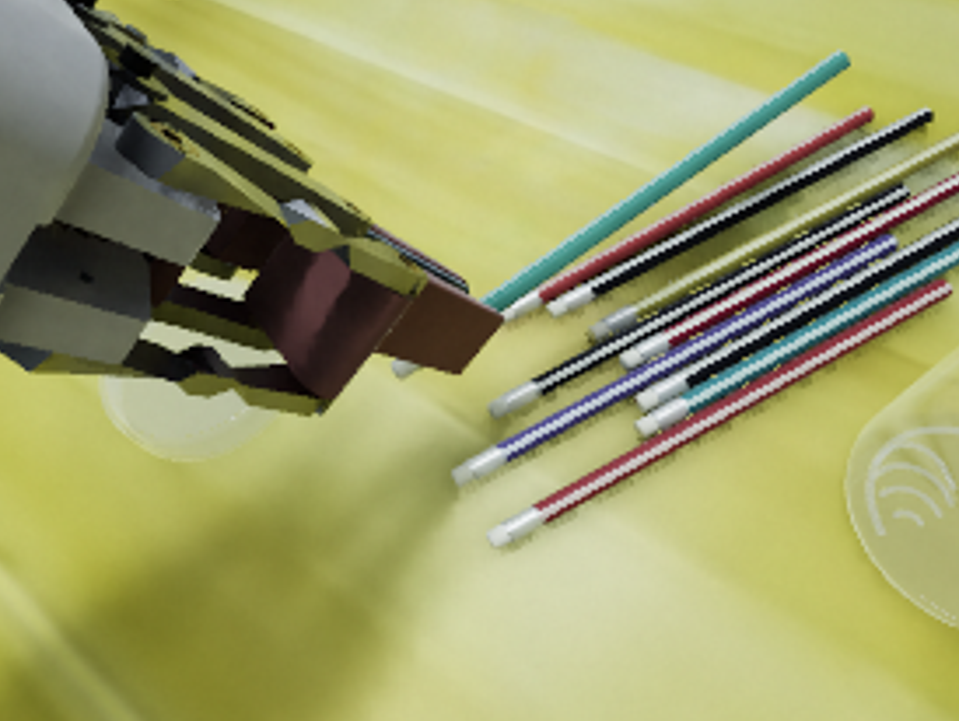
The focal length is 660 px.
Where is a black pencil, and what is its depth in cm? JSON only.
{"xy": [775, 327], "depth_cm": 22.8}
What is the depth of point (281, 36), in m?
0.36
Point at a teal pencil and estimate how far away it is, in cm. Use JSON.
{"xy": [733, 131], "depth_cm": 20.7}
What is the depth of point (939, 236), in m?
0.24
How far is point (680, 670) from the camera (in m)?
0.19
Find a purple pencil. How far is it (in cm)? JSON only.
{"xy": [806, 292], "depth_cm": 23.4}
